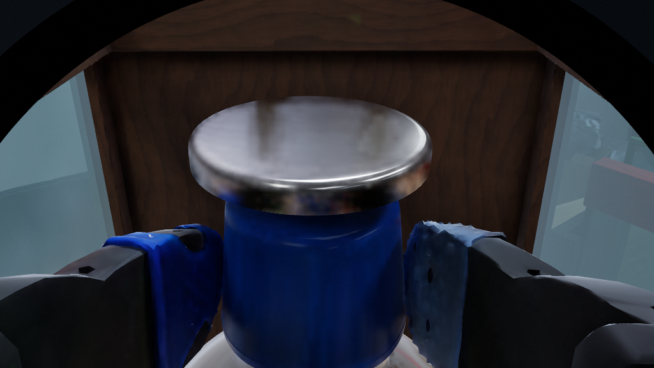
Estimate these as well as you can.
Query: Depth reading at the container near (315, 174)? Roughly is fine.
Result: Approximately 9 cm.
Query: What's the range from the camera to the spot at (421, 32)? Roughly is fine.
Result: 16 cm, roughly.
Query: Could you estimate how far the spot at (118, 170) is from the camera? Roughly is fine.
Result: The spot at (118, 170) sits about 18 cm away.
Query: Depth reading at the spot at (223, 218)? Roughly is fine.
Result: I'd say 19 cm.
